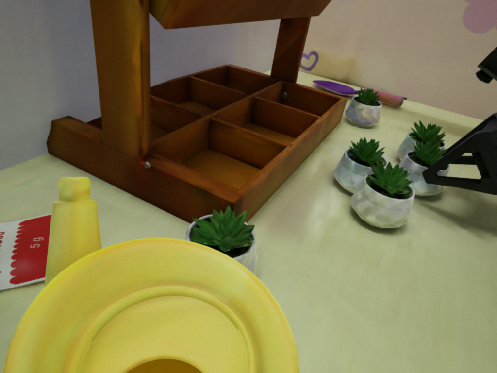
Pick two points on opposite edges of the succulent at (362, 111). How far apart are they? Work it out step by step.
True size ≈ 6.7 cm
Edge pixels: (361, 126), (365, 90)
Size in pixels = √((365 − 361)² + (126 − 90)²) = 36 px
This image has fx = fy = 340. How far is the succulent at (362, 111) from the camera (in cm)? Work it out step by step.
Depth = focal length × true size / size in pixels = 340 × 6.7 / 36 = 63.3 cm
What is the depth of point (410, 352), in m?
0.251
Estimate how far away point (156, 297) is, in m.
0.132
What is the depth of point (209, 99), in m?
0.591
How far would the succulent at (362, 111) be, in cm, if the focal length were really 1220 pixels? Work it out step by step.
Depth = focal length × true size / size in pixels = 1220 × 6.7 / 36 = 227.1 cm
